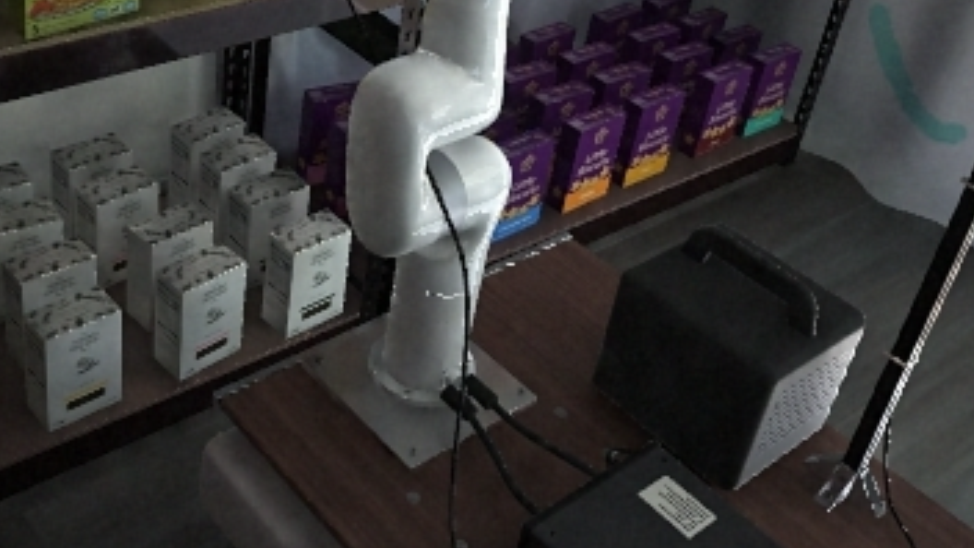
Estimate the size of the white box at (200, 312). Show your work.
Real size ≈ 19.2 cm
Endpoints: (200, 249), (200, 370)
Size in pixels = 370 - 249 = 121 px
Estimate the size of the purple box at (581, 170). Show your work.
Real size ≈ 20.9 cm
Endpoints: (571, 210), (597, 108)
Size in pixels = √((597 - 571)² + (210 - 108)²) = 105 px
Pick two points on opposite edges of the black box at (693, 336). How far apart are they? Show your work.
Real size ≈ 29.3 cm
Endpoints: (617, 287), (824, 421)
Size in pixels = √((824 - 617)² + (421 - 287)²) = 247 px
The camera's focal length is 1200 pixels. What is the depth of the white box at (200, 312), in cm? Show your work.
Depth = focal length × real size / size in pixels = 1200 × 19.2 / 121 = 190.4 cm
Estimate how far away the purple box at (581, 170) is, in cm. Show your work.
Depth = focal length × real size / size in pixels = 1200 × 20.9 / 105 = 238.9 cm
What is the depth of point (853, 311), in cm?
133.6
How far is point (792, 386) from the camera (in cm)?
127.5
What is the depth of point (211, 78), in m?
2.239
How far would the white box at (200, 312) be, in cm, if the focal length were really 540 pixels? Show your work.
Depth = focal length × real size / size in pixels = 540 × 19.2 / 121 = 85.7 cm
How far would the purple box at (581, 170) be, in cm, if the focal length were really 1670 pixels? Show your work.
Depth = focal length × real size / size in pixels = 1670 × 20.9 / 105 = 332.4 cm
